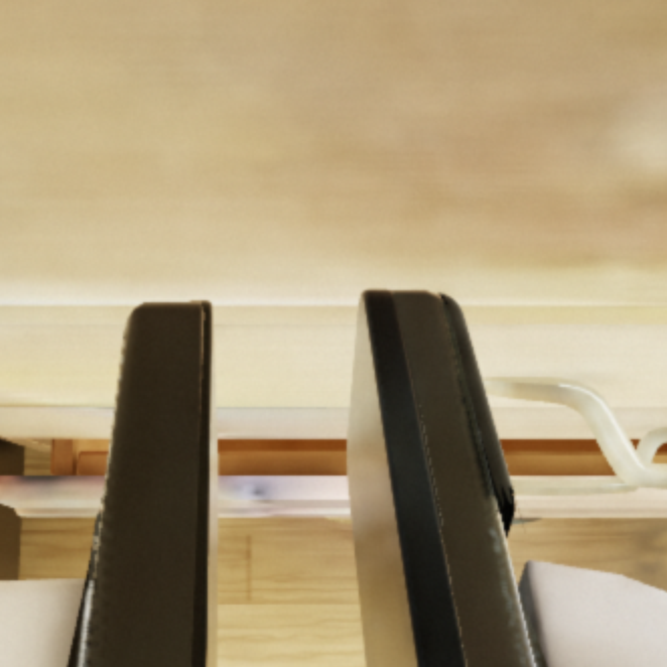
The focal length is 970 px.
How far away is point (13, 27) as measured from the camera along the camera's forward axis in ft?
0.187

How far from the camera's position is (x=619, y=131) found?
0.257ft

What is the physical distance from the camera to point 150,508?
0.060 meters

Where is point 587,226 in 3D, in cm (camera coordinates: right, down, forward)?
(2.7, -1.1, 10.5)

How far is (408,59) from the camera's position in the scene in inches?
2.52

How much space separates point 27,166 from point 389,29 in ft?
0.122

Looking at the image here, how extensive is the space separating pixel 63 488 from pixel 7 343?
291 millimetres

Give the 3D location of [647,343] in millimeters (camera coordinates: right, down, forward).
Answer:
(56, 2, 182)

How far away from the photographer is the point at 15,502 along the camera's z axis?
445 millimetres

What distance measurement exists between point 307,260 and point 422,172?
0.033 meters

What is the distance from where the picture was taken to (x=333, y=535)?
84.0 centimetres

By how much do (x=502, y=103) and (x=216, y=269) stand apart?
0.055 meters

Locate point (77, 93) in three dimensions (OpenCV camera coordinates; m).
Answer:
(-0.018, -0.017, 0.067)

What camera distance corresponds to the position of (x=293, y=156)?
81 millimetres

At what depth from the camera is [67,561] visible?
2.664 feet

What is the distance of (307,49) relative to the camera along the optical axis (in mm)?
62

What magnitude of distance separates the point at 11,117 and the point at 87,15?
0.058 feet
